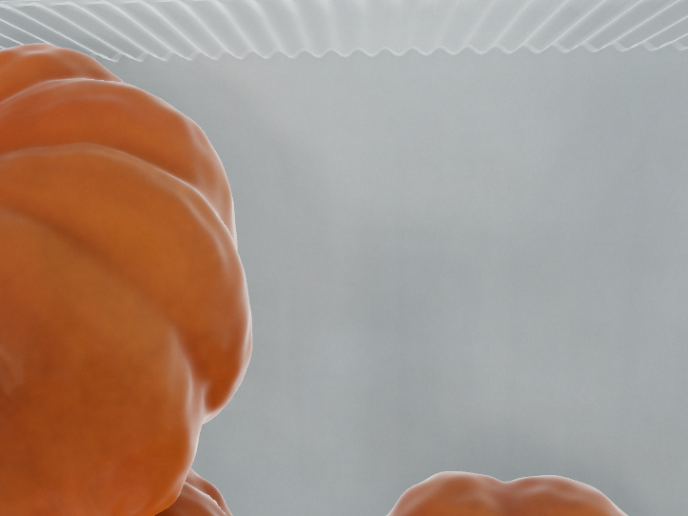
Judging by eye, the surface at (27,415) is 11.5 cm from the camera.
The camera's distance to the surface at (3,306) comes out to 11.4 cm.
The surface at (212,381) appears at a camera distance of 14.0 cm.
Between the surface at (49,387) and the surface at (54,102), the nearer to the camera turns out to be the surface at (49,387).
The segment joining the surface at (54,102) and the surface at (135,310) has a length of 3.4 cm.
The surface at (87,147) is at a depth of 13.0 cm.
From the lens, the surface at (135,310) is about 12.2 cm away.
